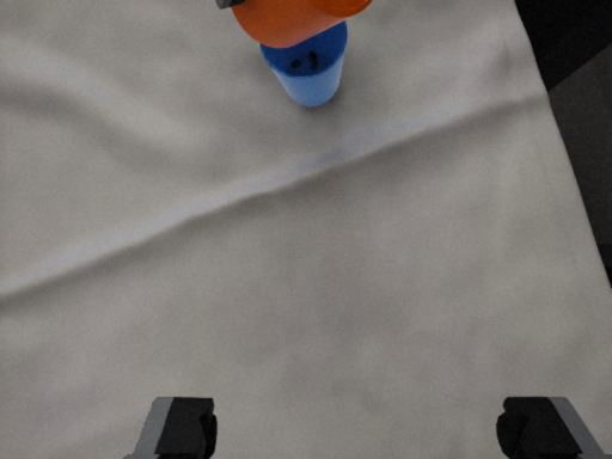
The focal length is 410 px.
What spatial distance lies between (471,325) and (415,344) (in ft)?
0.167

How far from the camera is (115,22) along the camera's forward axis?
0.401 m

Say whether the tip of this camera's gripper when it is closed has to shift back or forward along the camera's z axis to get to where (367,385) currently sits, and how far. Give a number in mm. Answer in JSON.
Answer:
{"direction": "forward", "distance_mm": 249}

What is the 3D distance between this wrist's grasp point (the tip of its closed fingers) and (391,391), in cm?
27.2

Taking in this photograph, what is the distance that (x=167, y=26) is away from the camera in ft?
1.296

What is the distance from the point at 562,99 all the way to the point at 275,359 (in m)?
1.059

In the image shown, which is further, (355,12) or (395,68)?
(395,68)

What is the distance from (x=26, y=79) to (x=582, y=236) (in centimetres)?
53.5

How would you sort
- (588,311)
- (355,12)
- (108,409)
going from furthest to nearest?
(108,409), (588,311), (355,12)

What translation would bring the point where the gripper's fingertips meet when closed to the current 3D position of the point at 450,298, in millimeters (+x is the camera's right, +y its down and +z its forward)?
(111, 10, 245)

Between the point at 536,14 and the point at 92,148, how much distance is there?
689 millimetres

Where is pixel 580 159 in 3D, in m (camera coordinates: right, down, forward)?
(0.692, -0.177, 1.039)

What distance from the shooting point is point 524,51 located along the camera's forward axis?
1.177 feet

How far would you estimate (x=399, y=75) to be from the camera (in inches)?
14.64

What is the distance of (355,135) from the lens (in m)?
0.373

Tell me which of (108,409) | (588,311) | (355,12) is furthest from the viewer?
(108,409)

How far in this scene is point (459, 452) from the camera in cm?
35.4

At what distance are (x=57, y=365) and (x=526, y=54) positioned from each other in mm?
516

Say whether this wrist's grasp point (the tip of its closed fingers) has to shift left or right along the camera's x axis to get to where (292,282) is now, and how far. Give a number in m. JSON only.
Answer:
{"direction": "left", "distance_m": 0.027}

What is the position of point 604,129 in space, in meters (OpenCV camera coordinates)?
(0.750, -0.251, 1.036)

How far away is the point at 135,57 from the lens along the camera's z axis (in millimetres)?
399

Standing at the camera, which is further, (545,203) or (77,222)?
(77,222)

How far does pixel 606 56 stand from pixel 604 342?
101.4 centimetres

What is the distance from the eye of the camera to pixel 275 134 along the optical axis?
0.380 m

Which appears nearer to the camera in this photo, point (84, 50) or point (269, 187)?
point (269, 187)

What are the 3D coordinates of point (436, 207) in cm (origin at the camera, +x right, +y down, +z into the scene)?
(11.6, -2.0, 36.3)

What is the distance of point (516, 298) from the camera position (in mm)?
353
